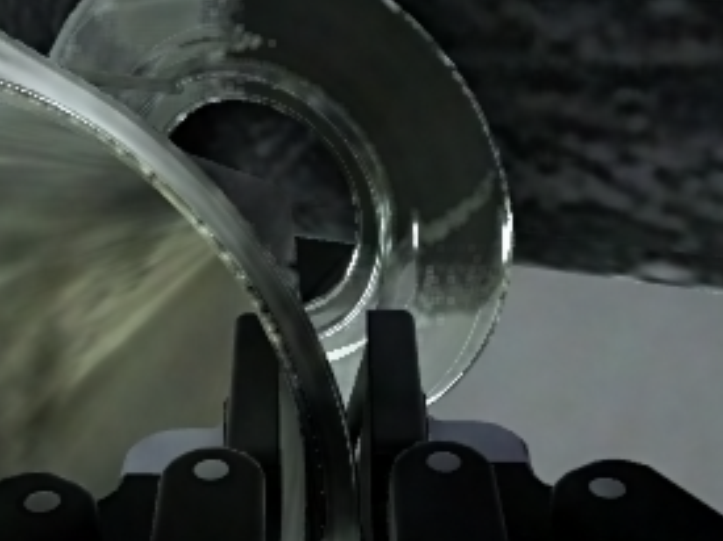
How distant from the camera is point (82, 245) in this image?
24.0cm

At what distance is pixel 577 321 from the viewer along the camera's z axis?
49.94 inches

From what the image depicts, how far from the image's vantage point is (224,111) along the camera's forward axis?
267 millimetres

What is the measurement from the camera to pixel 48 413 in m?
0.237

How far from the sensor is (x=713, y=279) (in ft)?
0.794

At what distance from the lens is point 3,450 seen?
23.3 centimetres

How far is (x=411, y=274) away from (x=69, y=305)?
0.061 m

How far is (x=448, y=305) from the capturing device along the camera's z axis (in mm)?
252

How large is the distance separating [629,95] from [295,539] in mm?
95

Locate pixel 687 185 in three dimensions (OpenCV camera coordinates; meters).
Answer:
(0.055, -0.014, 0.235)

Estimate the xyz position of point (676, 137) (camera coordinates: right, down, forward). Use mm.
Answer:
(52, -22, 233)

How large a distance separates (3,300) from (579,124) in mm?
103

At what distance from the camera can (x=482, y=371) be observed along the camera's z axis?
4.374 feet

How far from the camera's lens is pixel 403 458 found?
161mm

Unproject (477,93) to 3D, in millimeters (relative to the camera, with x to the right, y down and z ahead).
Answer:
(20, -31, 244)

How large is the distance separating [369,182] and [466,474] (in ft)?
0.309

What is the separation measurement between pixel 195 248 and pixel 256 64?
36 mm
